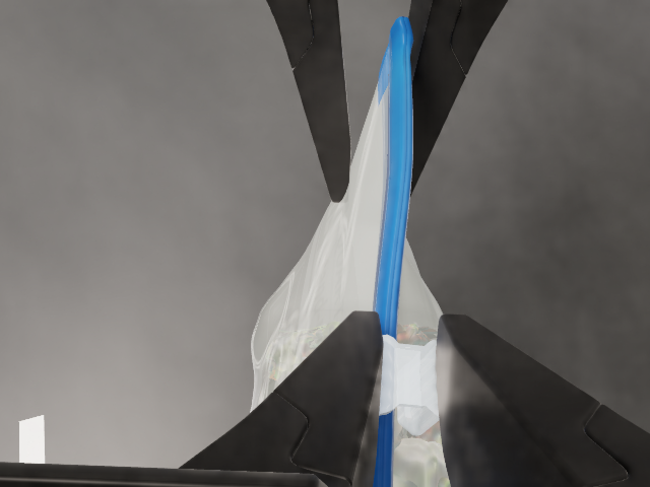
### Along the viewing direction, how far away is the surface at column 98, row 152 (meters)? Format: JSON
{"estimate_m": 0.320}

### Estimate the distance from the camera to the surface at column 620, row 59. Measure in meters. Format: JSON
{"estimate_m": 0.343}

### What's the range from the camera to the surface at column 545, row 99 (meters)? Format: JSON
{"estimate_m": 0.332}

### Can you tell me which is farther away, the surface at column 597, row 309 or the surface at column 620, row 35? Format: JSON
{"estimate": "surface at column 620, row 35"}

